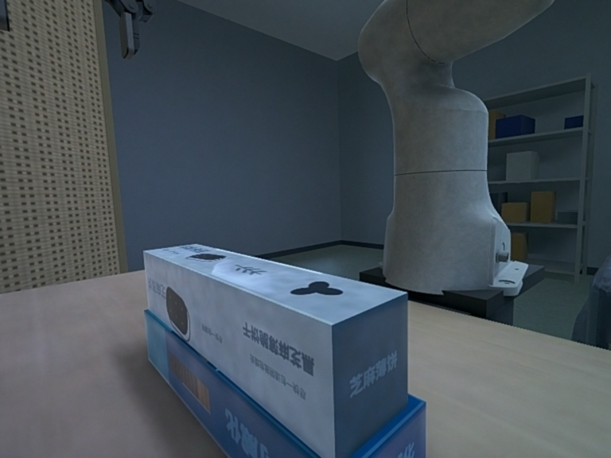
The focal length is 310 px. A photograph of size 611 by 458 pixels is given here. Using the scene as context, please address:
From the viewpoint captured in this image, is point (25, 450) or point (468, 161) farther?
point (468, 161)

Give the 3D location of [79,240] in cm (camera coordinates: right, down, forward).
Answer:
(-66.8, 3.4, 93.0)

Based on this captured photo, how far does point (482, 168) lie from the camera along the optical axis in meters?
0.365

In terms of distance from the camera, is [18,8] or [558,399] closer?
[558,399]

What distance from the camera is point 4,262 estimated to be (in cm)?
73.0

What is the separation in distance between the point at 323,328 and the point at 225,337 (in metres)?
0.073

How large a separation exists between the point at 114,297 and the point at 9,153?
610mm

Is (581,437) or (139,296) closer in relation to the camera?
(581,437)

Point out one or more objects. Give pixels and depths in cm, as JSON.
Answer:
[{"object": "white cookie box", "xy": [332, 350], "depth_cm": 9.6}, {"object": "blue cookie box", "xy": [191, 384], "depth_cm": 18.7}]

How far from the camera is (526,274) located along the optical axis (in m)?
0.408

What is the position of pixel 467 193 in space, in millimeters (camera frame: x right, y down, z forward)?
(185, -40, 358)

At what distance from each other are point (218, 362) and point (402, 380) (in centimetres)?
9.1

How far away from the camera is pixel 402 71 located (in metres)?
0.390

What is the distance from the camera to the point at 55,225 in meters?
0.855

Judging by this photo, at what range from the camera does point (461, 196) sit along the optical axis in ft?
1.172

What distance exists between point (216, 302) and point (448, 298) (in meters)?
0.287

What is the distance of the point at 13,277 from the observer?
748 millimetres

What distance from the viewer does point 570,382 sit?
0.208m
